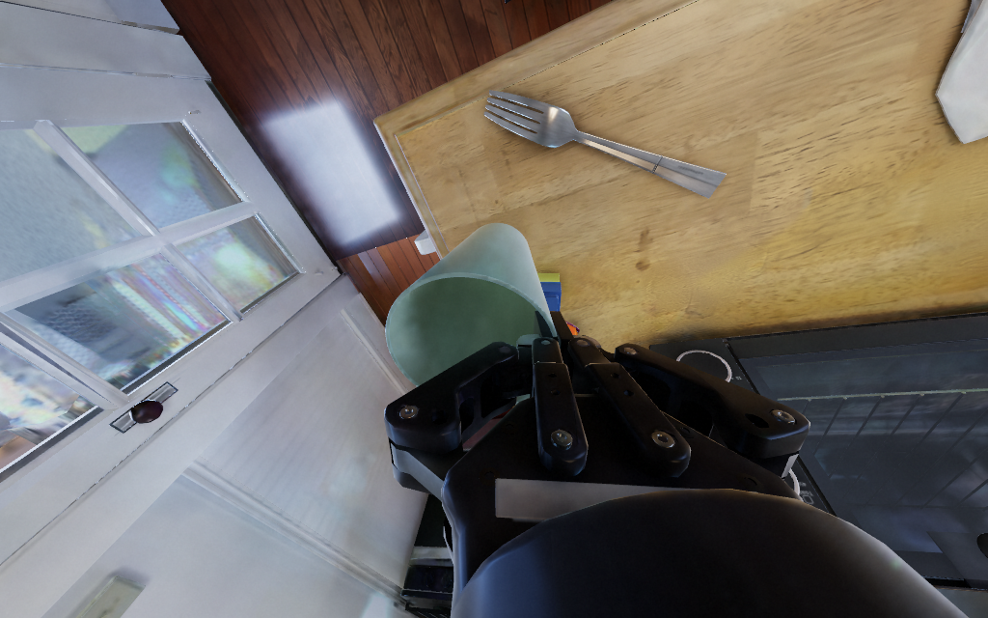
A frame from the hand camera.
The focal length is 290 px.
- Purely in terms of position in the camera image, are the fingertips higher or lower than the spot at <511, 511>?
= higher
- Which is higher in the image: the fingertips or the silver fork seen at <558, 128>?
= the silver fork seen at <558, 128>
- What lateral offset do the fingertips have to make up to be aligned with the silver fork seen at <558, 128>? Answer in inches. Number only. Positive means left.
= -0.7
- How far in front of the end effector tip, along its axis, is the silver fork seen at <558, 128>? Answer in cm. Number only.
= 10.2
